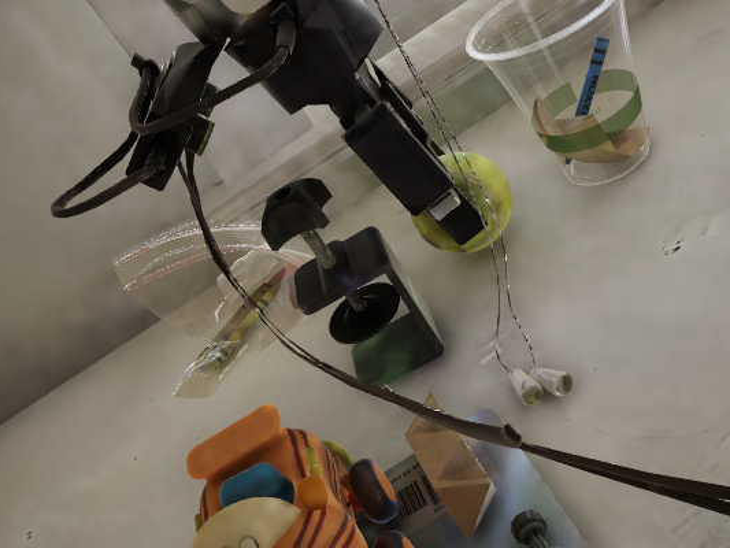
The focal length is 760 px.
Input: Need depth of the point at x=711, y=502 from the camera.
Output: 170 mm
Input: Need depth of the blind cord seen at x=564, y=381 from the camera.
Output: 359 mm
Input: Need depth of the orange toy car seen at x=285, y=495 from the camera.
Output: 312 mm
